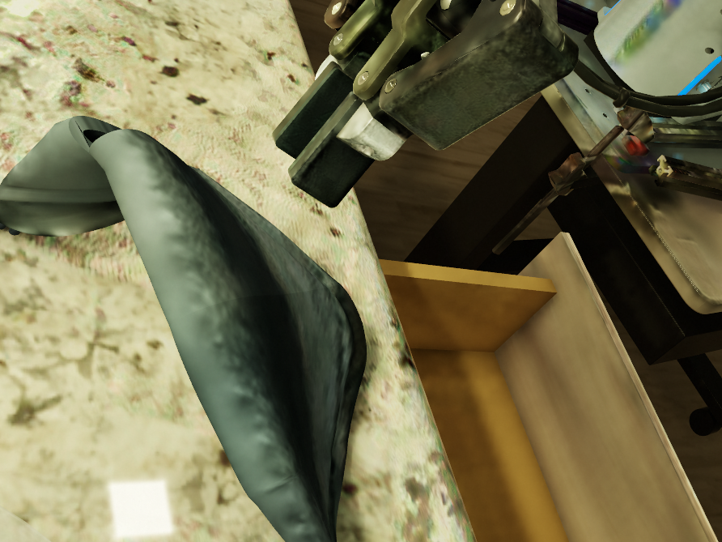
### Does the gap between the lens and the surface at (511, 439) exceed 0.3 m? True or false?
True

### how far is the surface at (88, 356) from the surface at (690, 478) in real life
1.894 m

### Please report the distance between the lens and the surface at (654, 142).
1.045 m

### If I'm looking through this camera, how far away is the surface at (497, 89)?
0.280 m

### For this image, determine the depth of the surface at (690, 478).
2.017 m

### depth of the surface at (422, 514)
0.407 m

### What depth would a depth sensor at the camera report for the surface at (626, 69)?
1.056 m

